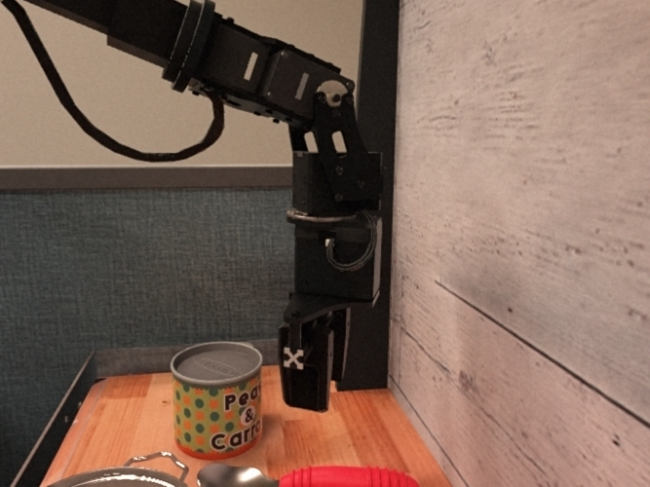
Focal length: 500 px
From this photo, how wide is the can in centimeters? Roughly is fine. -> 6 centimeters
